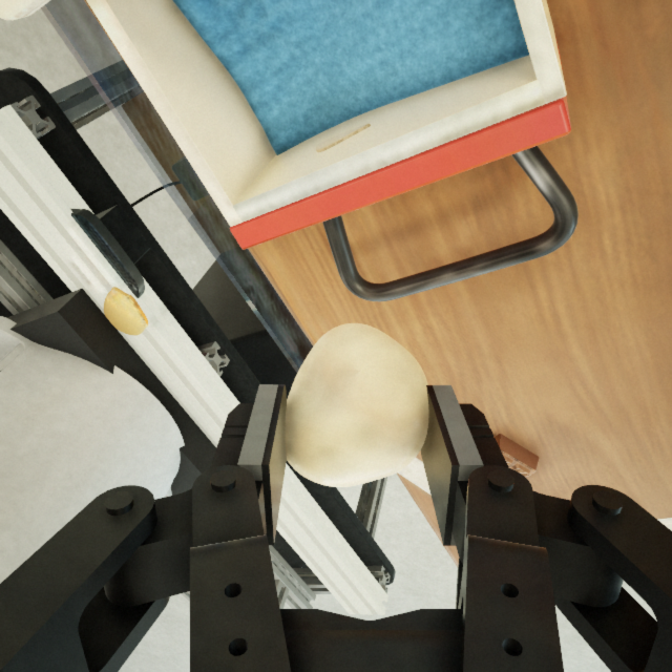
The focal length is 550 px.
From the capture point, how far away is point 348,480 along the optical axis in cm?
15.1

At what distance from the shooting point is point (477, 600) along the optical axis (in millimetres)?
77

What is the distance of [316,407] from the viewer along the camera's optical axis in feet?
0.46

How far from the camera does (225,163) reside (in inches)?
7.43

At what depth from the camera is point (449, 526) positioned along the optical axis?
4.77 inches

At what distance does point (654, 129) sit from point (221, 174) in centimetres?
16.8

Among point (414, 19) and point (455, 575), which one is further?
point (455, 575)

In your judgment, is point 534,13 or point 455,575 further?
point 455,575

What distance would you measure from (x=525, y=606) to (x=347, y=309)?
241 mm

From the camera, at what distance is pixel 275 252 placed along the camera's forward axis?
299 mm

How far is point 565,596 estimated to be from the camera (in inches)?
4.15

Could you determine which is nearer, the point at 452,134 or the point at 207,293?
the point at 452,134

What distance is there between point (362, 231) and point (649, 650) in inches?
8.42

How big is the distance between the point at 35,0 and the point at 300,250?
166mm

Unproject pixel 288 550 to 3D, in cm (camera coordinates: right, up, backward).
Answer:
(-4.8, -21.7, -55.9)

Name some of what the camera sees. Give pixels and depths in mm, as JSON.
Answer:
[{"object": "potato", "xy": [363, 371], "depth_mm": 134}, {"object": "red fronted drawer", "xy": [441, 114], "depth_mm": 155}]

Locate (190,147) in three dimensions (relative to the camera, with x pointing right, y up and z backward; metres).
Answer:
(-0.047, 0.061, -0.178)

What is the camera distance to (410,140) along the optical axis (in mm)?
158
